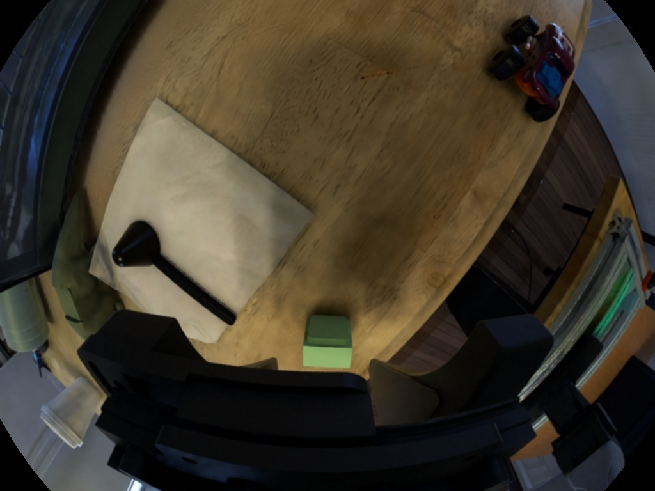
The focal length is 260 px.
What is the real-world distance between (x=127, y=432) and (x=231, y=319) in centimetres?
15.6

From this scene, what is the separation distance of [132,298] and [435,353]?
154.4cm

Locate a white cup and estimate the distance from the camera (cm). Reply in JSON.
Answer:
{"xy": [82, 390], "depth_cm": 23.2}

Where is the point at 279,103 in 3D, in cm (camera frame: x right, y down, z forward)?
(-2.9, -8.5, 13.5)

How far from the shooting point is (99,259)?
158mm

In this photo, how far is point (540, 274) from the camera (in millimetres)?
1161

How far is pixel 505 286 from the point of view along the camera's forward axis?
1031 millimetres

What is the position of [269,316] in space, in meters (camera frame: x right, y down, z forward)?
(-0.044, 0.053, 0.184)

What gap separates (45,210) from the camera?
111 millimetres

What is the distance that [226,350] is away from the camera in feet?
0.652

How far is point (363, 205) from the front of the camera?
15.5 centimetres

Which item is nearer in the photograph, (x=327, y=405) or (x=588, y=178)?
(x=327, y=405)

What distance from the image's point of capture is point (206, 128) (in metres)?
0.139

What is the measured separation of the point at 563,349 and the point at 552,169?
129.3 cm

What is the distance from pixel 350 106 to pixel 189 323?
0.668ft

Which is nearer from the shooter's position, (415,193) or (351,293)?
(415,193)

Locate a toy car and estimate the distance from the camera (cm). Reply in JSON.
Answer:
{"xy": [544, 70], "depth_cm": 7.9}

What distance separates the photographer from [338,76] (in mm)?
128
